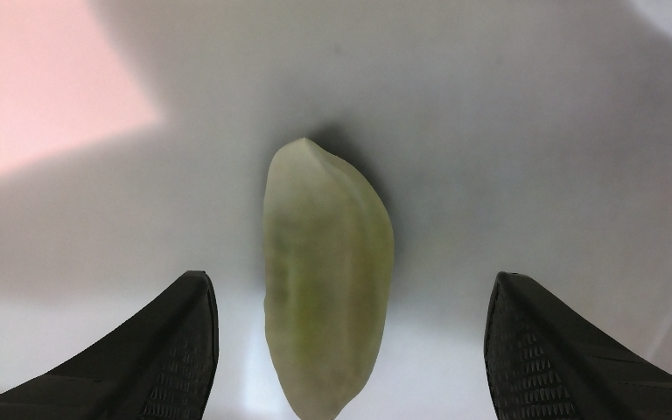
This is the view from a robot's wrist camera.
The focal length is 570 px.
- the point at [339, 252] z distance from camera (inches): 4.8
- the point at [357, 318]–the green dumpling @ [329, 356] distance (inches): 0.4
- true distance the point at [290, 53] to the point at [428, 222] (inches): 2.1
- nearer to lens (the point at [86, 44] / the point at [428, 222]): point at [86, 44]
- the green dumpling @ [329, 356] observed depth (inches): 4.8
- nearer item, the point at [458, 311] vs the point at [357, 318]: point at [357, 318]
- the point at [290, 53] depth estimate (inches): 5.0
